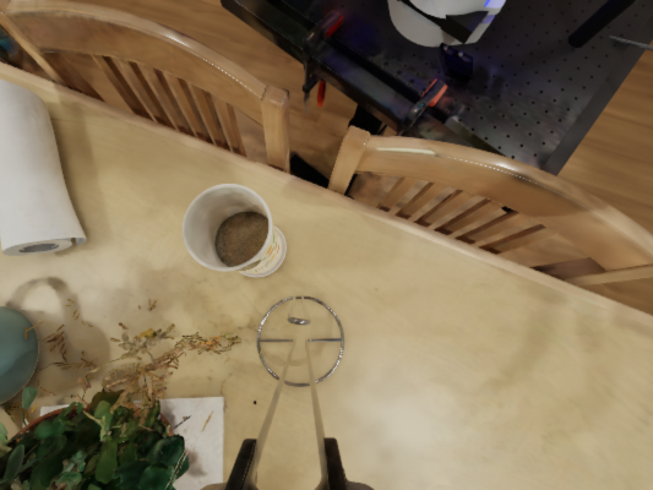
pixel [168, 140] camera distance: 43.0 cm
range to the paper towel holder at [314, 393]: 19.3 cm
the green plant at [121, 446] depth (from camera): 21.8 cm
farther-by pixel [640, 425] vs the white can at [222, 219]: 12.1 cm
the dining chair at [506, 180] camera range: 37.5 cm
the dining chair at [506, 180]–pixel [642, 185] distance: 160.1 cm
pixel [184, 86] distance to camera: 42.2 cm
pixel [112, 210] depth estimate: 40.3 cm
